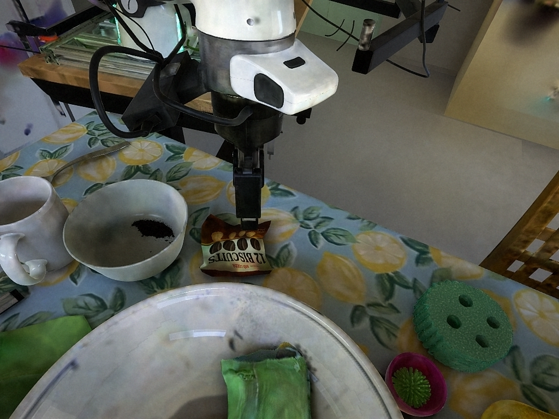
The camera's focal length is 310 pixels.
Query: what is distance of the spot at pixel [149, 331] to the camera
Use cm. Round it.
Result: 33
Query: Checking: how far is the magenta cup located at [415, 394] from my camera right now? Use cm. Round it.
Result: 31
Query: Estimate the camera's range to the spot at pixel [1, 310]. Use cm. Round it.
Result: 37
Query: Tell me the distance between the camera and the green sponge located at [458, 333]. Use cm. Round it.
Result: 35
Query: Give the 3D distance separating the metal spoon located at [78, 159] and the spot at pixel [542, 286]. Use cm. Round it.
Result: 94
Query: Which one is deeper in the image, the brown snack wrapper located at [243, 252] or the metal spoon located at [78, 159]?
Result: metal spoon
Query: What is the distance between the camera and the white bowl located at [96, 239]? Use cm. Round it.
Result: 43
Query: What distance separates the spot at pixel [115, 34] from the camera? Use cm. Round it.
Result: 86
